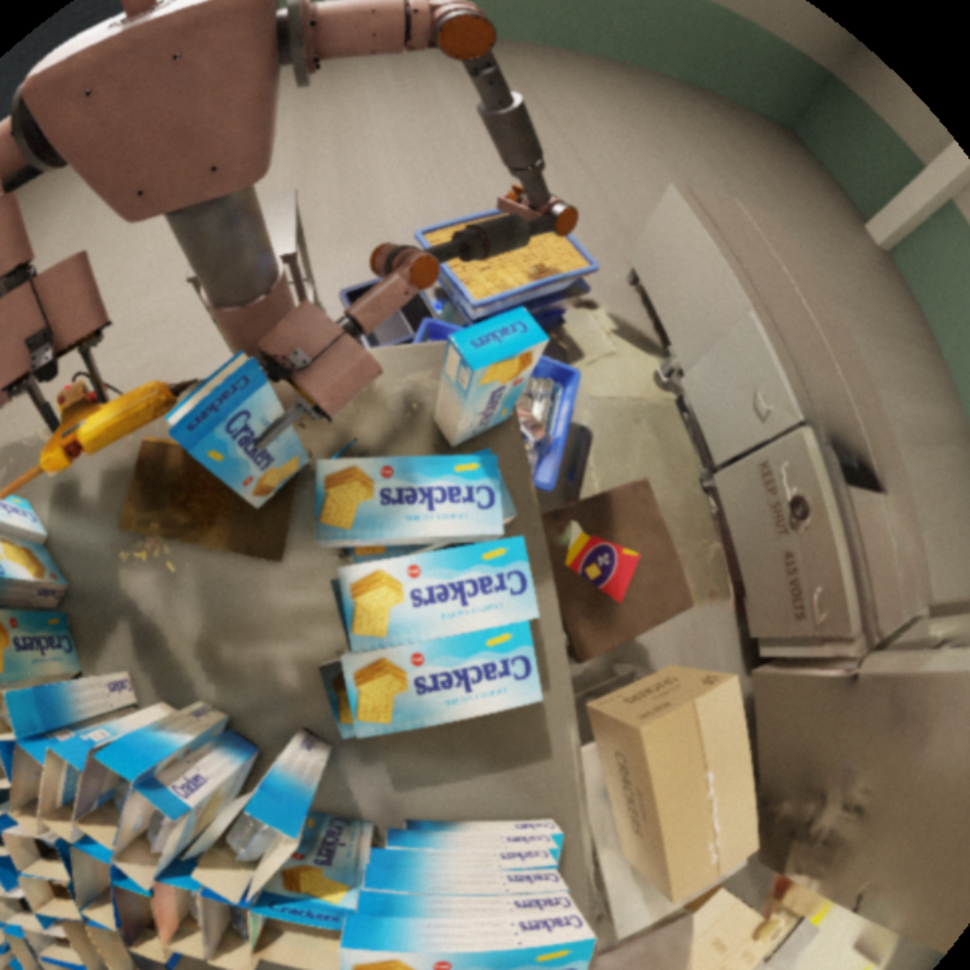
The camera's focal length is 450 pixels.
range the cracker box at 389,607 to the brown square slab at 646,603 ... 643 mm.
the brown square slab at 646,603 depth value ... 928 mm.
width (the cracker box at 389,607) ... 110 mm.
